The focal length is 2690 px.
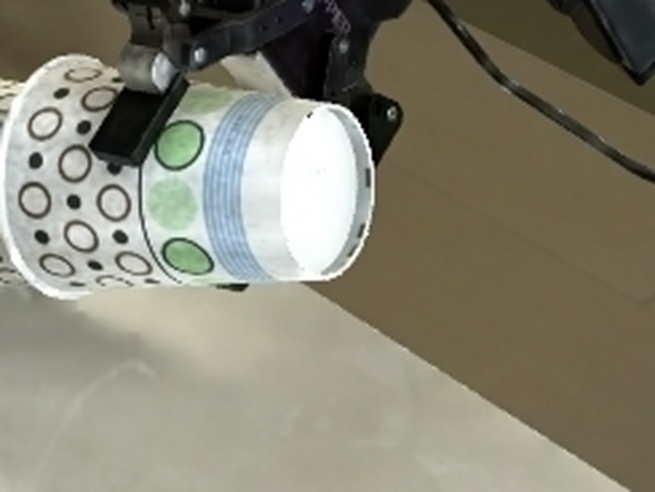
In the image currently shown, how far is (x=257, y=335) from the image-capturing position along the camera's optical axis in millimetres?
1009

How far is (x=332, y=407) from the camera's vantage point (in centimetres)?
96.5

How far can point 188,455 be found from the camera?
3.076ft

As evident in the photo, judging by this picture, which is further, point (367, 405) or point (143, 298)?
point (143, 298)

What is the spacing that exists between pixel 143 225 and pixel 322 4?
4.54 inches

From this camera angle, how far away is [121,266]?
3.106ft

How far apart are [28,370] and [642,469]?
1568 millimetres

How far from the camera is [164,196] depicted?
0.923 meters

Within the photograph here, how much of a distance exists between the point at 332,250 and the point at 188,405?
7.9cm

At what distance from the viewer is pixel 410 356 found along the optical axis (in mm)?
996

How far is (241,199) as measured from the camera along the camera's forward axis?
90.9 cm

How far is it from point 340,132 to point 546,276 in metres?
1.885

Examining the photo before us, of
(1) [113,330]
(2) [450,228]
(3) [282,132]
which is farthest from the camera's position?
(2) [450,228]

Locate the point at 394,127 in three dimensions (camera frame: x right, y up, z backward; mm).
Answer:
(26, 45, -1028)

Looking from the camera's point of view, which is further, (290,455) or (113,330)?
(113,330)

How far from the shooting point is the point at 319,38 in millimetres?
986

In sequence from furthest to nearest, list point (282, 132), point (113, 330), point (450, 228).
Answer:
1. point (450, 228)
2. point (113, 330)
3. point (282, 132)

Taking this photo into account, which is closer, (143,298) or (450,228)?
(143,298)

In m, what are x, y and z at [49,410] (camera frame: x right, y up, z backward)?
(-0.099, -0.059, -0.964)

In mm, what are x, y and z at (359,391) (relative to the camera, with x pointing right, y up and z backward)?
(12, -53, -974)

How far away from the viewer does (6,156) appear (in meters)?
0.951

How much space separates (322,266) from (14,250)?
0.110 metres

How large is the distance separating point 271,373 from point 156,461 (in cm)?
7.0
